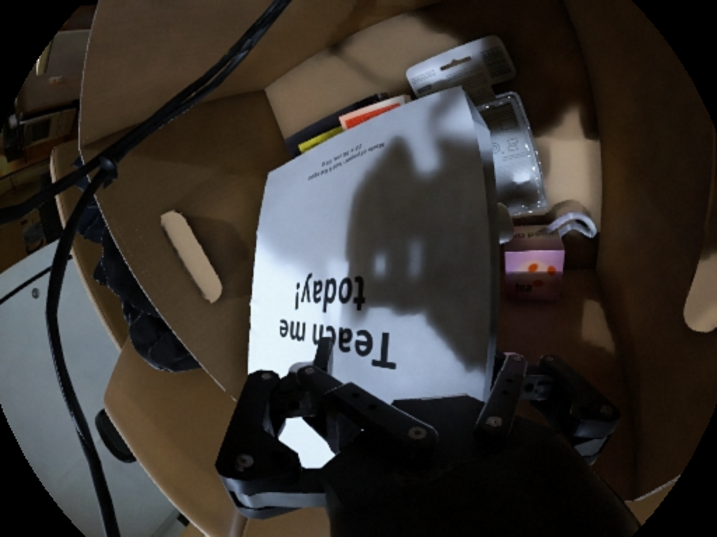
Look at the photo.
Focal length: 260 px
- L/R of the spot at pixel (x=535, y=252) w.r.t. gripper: Right.
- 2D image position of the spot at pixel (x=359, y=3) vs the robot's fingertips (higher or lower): Higher.
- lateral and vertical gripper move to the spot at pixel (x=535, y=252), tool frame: Right by 14 cm; up by 6 cm.
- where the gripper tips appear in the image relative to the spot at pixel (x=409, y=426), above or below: Above.
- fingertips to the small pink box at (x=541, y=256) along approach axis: 4 cm.
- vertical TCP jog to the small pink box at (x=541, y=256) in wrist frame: Up by 5 cm.
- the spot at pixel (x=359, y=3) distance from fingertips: 27 cm.
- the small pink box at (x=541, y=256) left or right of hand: Right.
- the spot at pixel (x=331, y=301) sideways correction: Left by 5 cm.
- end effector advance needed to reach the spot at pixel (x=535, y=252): 5 cm.
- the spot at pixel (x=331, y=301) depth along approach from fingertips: 2 cm.
